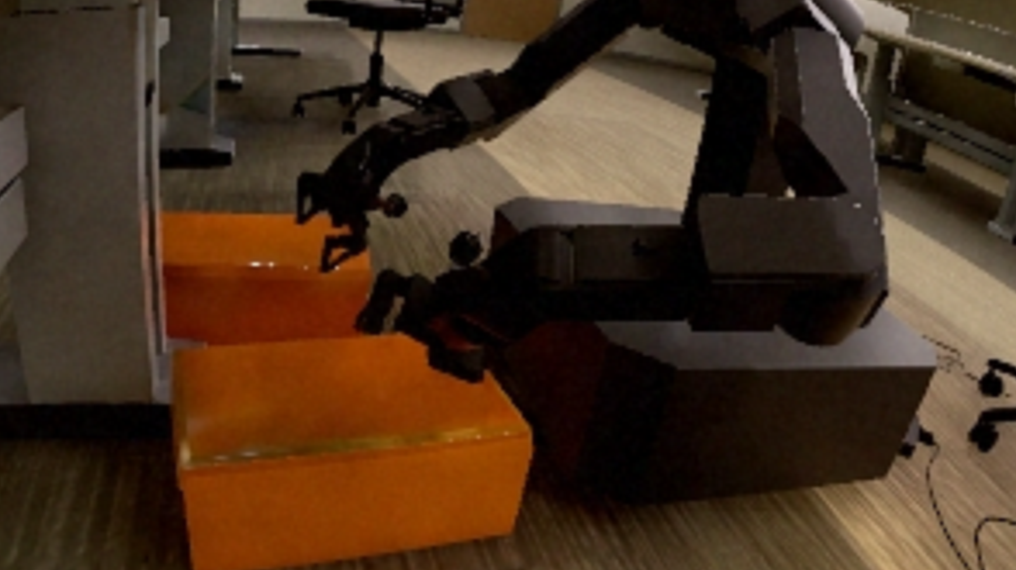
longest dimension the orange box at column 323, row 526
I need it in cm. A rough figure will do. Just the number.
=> 39
